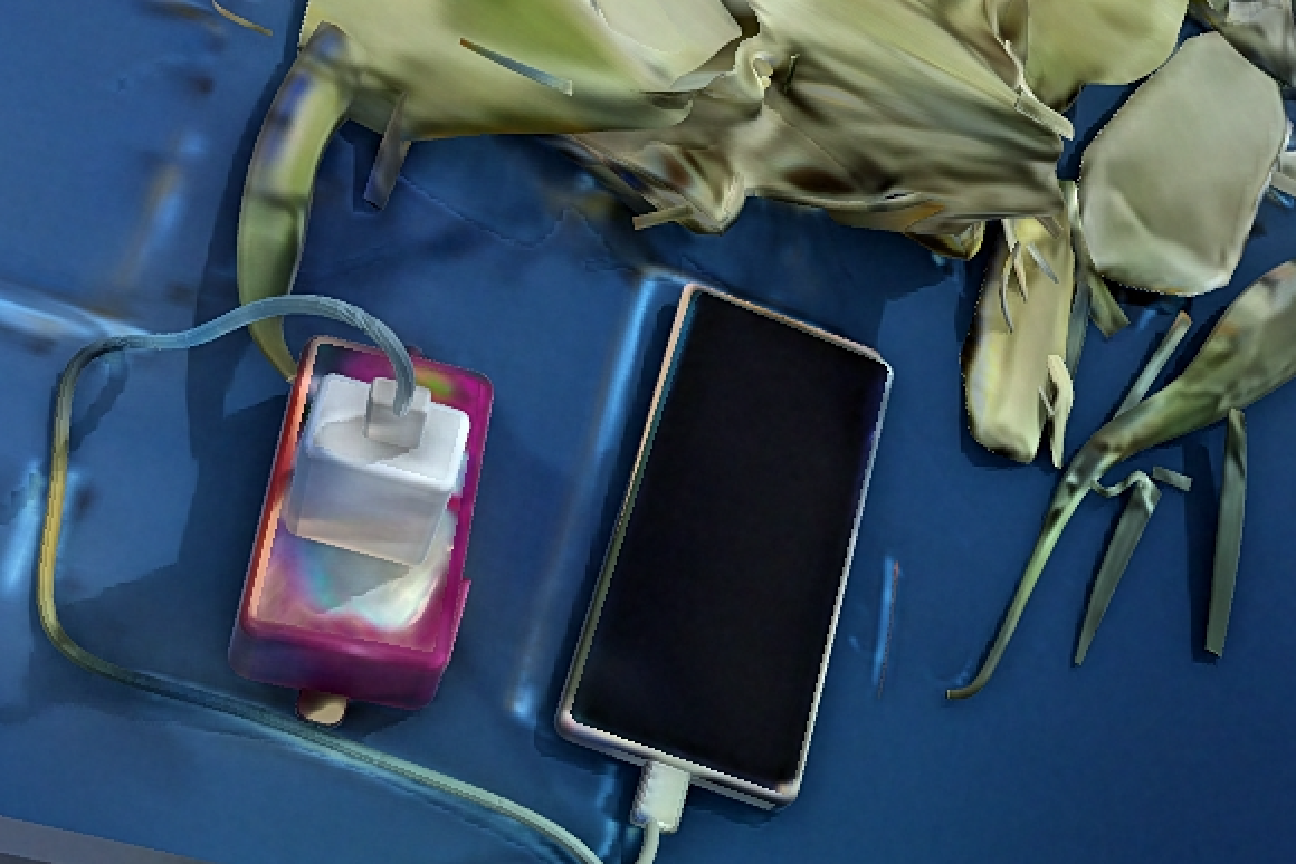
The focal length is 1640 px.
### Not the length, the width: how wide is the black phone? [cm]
Measured across, the black phone comes to 7.8 centimeters.

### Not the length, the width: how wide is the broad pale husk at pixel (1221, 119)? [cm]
Measured across, the broad pale husk at pixel (1221, 119) comes to 6.6 centimeters.

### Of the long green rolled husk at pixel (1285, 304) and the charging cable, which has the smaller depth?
Of the long green rolled husk at pixel (1285, 304) and the charging cable, nearest the camera position is the charging cable.

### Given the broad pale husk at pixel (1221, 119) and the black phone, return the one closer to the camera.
When the broad pale husk at pixel (1221, 119) and the black phone are compared by distance to the camera, the closer is the black phone.

